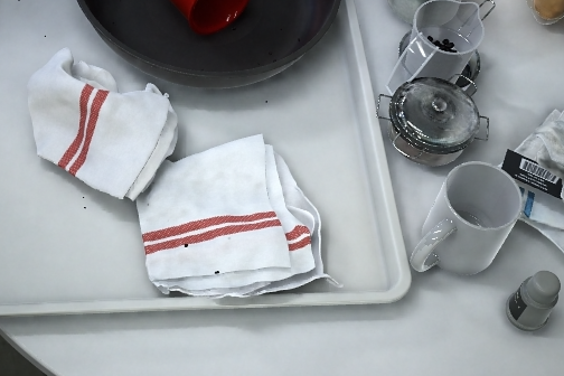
A gripper closing on the small grey container @ (537,309) needs an opening of about 4 cm.
The small grey container @ (537,309) and the red mug @ (222,0) sit about 51 cm from each other.
The picture puts the red mug @ (222,0) at a depth of 134 cm.
